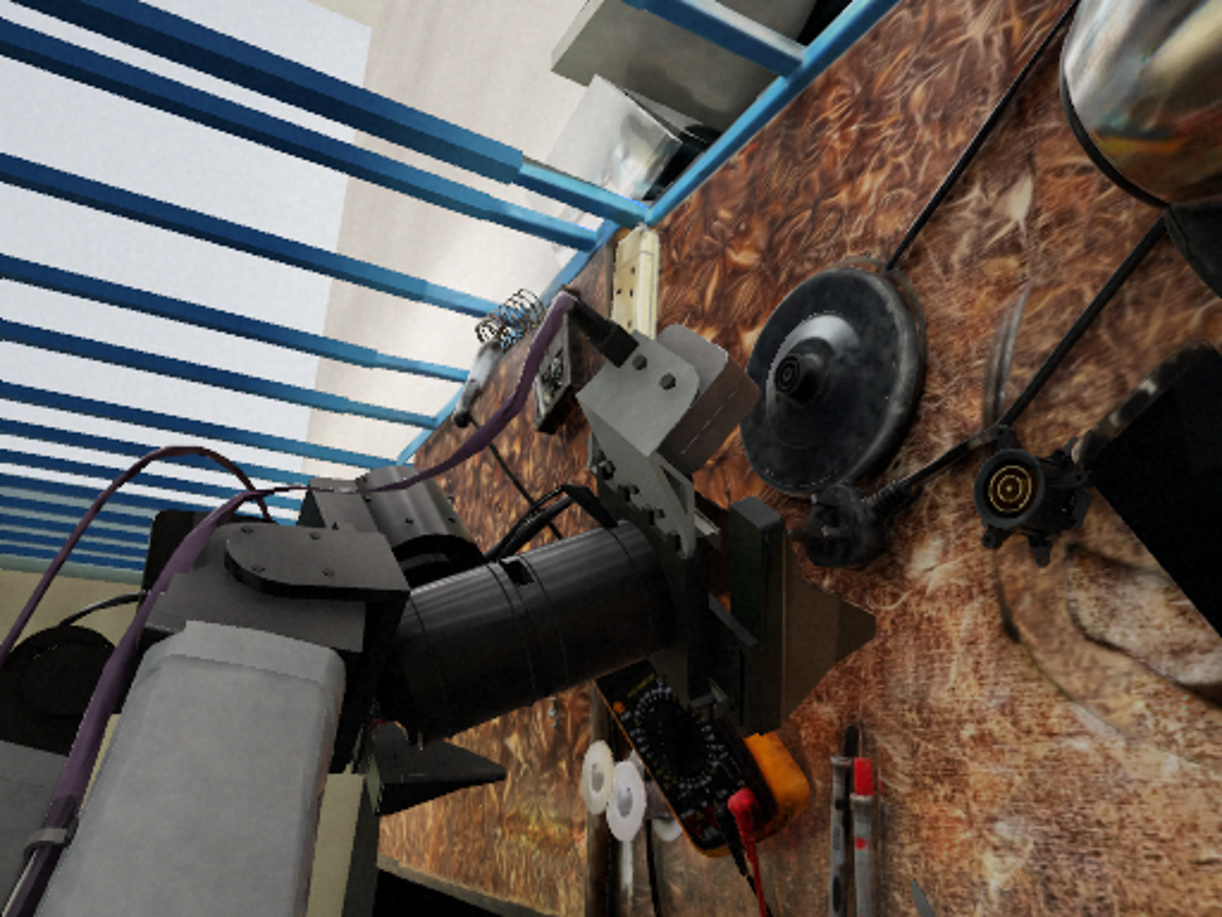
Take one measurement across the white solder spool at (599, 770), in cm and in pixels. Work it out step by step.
Physical size ≈ 4.9 cm
Edge pixels: (589, 811), (606, 745)
Size in the image = √((606 - 589)² + (811 - 745)²) = 68 px
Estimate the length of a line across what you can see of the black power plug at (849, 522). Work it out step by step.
Physical size ≈ 4.8 cm
Edge pixels: (847, 482), (853, 567)
Size in the image = √((853 - 847)² + (567 - 482)²) = 85 px
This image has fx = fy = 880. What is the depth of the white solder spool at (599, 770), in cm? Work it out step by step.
Distance from the camera = focal length × physical size / size in the image = 880 × 4.9 / 68 = 63.4 cm
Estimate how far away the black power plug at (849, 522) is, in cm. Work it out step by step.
Distance from the camera = focal length × physical size / size in the image = 880 × 4.8 / 85 = 49.7 cm
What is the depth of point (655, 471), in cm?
29.8
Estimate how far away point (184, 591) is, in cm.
25.6
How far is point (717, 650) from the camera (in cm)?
36.1
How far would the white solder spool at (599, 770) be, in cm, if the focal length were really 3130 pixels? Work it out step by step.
Distance from the camera = focal length × physical size / size in the image = 3130 × 4.9 / 68 = 225.5 cm
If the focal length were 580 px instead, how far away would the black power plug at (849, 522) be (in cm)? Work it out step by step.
Distance from the camera = focal length × physical size / size in the image = 580 × 4.8 / 85 = 32.8 cm
